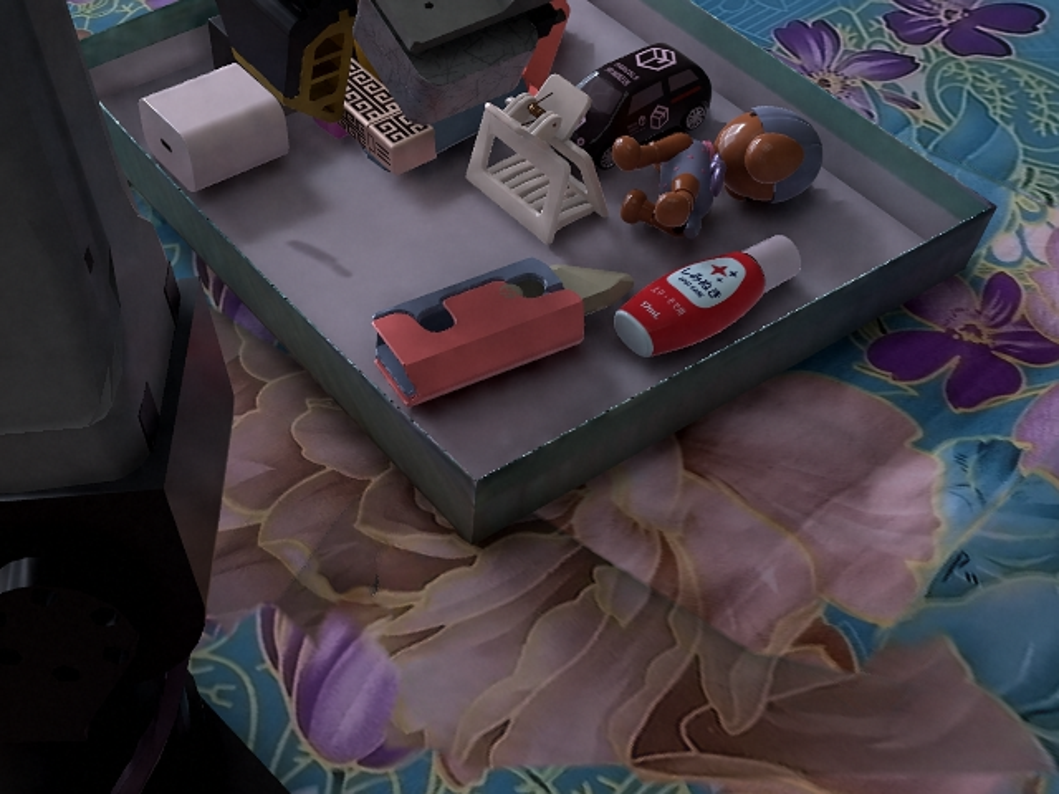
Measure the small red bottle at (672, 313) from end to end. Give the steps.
True size: about 5.8 cm
Opposite edges: (622, 339), (761, 269)
Size in the image = sqrt((761 - 622)^2 + (339 - 269)^2) = 156 px
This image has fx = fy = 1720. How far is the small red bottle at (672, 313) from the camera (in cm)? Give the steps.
Distance from the camera = focal length * true size / size in the image = 1720 * 5.8 / 156 = 63.9 cm
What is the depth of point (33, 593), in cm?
36.3
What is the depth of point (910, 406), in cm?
59.9
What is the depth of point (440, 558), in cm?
54.5
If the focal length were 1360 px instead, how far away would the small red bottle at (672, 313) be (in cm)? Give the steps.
Distance from the camera = focal length * true size / size in the image = 1360 * 5.8 / 156 = 50.6 cm
